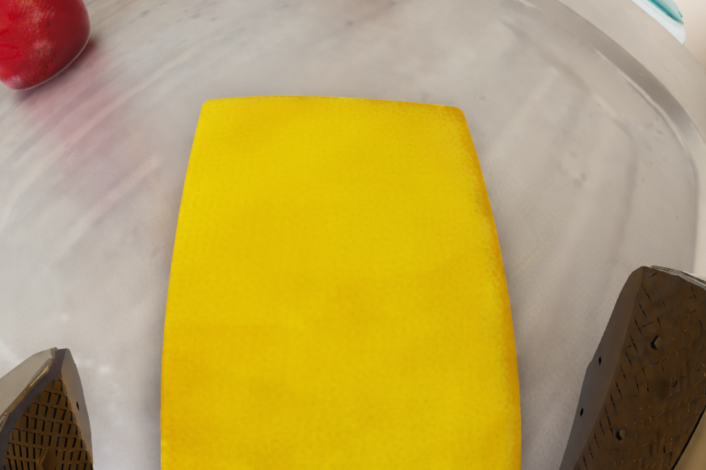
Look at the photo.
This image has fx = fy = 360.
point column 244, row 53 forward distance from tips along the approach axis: 83 mm
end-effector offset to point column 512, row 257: right by 56 mm, then up by 16 mm, then forward by 32 mm
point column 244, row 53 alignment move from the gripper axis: left by 34 mm, then up by 92 mm
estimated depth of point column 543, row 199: 108 mm
